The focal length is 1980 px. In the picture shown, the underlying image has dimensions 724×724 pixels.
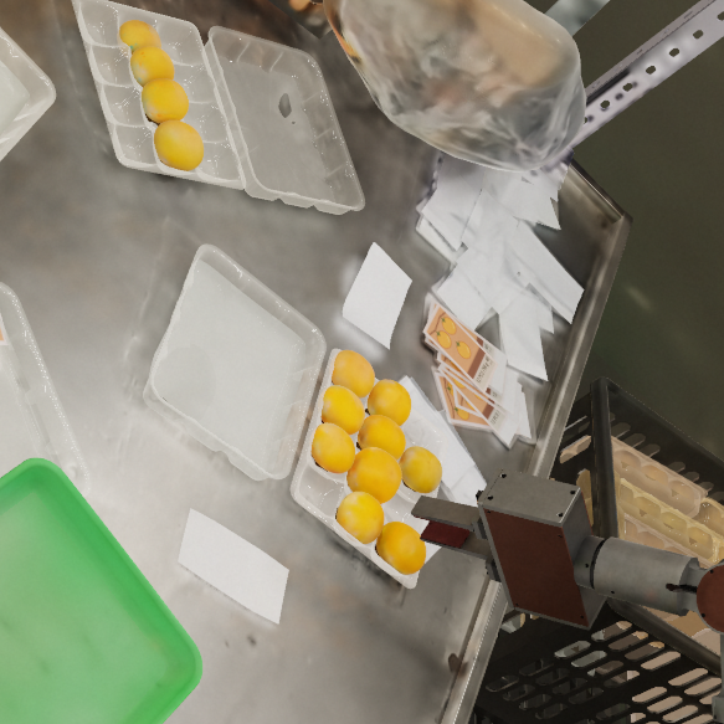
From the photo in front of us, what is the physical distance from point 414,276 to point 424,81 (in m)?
0.219

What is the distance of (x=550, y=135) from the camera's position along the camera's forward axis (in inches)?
87.94

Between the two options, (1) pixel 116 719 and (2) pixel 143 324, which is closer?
(1) pixel 116 719

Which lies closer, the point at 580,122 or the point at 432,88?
the point at 432,88

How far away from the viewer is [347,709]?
179.1 cm

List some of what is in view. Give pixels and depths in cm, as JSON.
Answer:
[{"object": "clear plastic bag", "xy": [463, 71], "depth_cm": 212.3}, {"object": "white paper", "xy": [199, 552], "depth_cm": 175.8}, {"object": "open clear container", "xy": [210, 363], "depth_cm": 188.4}]

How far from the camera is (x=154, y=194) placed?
196.1 centimetres

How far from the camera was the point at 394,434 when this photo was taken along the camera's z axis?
1.953 m

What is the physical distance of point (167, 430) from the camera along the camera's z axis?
180.9 cm

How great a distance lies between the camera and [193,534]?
5.785 ft

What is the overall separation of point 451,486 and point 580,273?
1.610 feet

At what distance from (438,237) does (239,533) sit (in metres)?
0.580

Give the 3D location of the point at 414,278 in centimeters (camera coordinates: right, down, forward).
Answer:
(5.8, -9.2, 219.4)

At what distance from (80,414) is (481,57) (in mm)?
634

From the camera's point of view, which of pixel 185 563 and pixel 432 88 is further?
pixel 432 88

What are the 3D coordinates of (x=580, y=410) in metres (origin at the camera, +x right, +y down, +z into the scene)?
(0.269, 0.060, 2.434)

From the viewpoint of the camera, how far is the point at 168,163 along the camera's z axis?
1960 millimetres

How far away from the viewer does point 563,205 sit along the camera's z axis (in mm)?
2496
